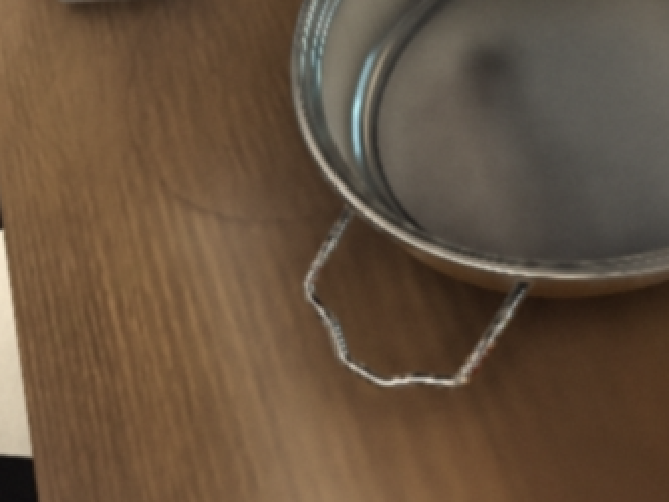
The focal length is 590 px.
Prompt: Need the farther of the spot at (x=510, y=55) and the spot at (x=410, y=484) from the camera. Reply in plain English.
Response: The spot at (x=510, y=55).

Prompt: How far into the scene is the spot at (x=252, y=500), counting from the camera? Reply in plain English.
Response: 123 millimeters.

Prompt: The spot at (x=23, y=190) further away than the spot at (x=579, y=160)? (yes/no)
Response: Yes.

Prompt: So how far is the spot at (x=75, y=458) from the spot at (x=252, y=500)? Reply in plain English.
Response: Around 49 millimeters.

Prompt: How far back from the lens is the spot at (x=75, y=458)? Reply in plain English.
Response: Depth: 136 millimeters.

